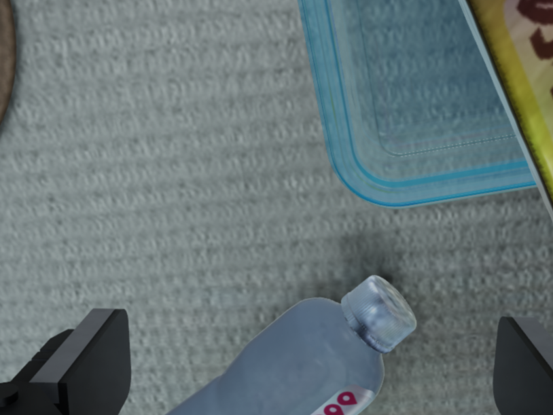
The range from the camera to the spot at pixel x=62, y=42 is 27.4 cm.
The spot at pixel x=390, y=245 has a depth from the camera of 29.3 cm.
The spot at pixel x=75, y=146 is at a depth of 29.0 cm.
The distance between the lens and the spot at pixel x=167, y=222 is 30.0 cm.
The distance from the spot at pixel x=133, y=76 to the spot at pixel x=62, y=42 is 3.2 cm.
The segment joining the spot at pixel x=495, y=58 and the spot at pixel x=174, y=298 has a length of 20.4 cm.
Seen from the camera, the spot at pixel x=133, y=76 lies at a depth of 27.7 cm.
